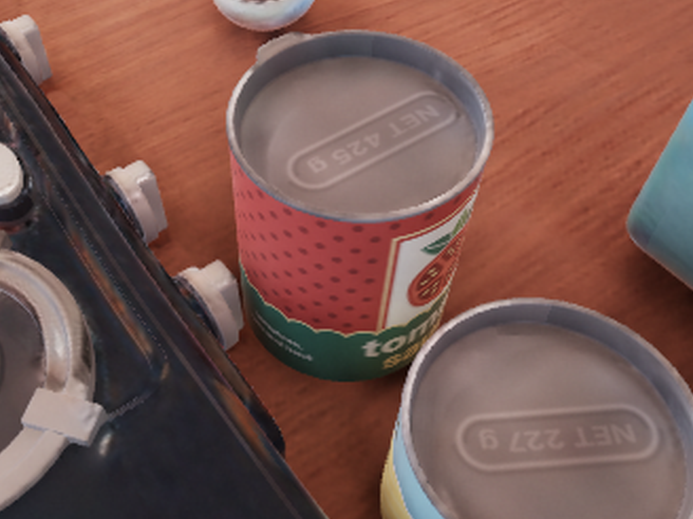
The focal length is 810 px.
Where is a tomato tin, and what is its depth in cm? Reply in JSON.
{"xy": [372, 123], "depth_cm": 20.8}
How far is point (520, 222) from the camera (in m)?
0.280
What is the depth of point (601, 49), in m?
0.330
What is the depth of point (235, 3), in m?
0.321
